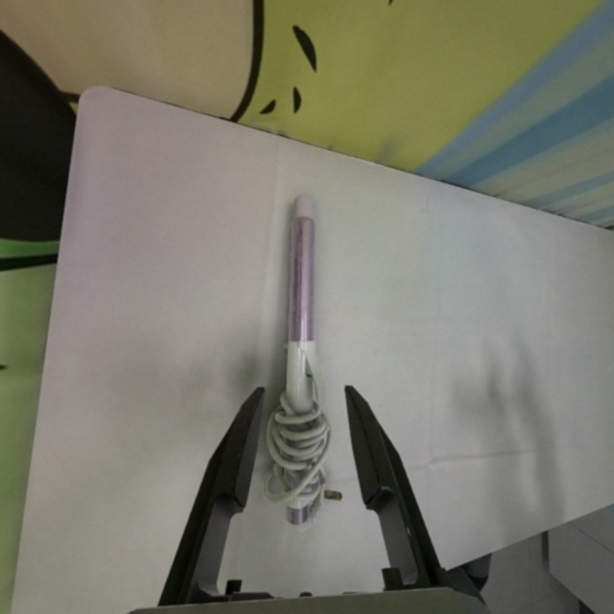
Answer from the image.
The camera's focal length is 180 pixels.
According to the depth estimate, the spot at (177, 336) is 194 millimetres from the camera.
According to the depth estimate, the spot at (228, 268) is 210 millimetres from the camera.
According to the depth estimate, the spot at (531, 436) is 328 millimetres from the camera.
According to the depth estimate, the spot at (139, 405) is 183 millimetres from the camera.
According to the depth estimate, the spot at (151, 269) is 190 millimetres from the camera.
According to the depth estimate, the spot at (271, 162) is 228 millimetres from the camera.
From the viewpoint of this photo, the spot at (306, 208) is 209 millimetres away.
